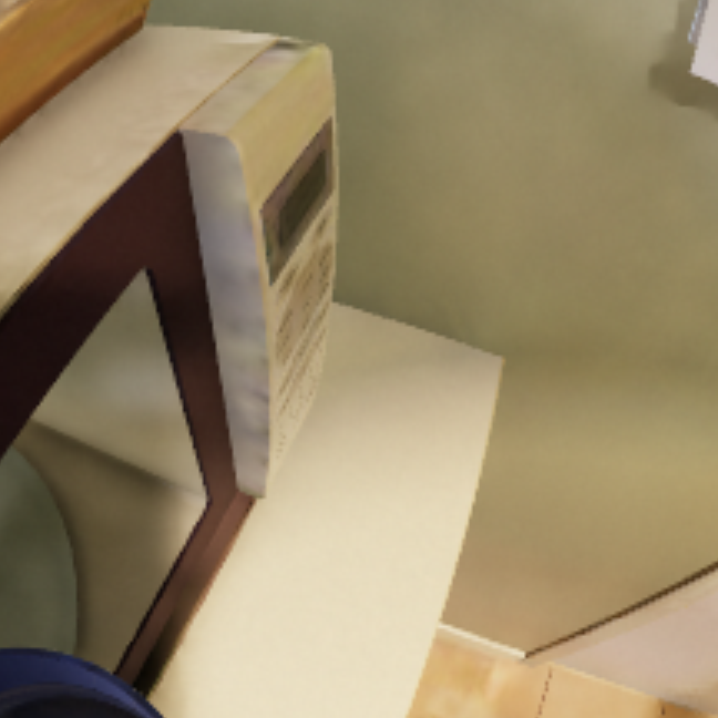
> Figure out whether the point at x=473, y=94 or the point at x=71, y=629 is nearer the camera.
The point at x=71, y=629.
> Can you measure the point at x=270, y=606 to the point at x=437, y=204?
About 12.4 inches.
> please estimate depth for the point at x=437, y=204
About 17.0 inches.
> How far is the point at x=254, y=171 from the point at x=473, y=94?
About 8.7 inches.
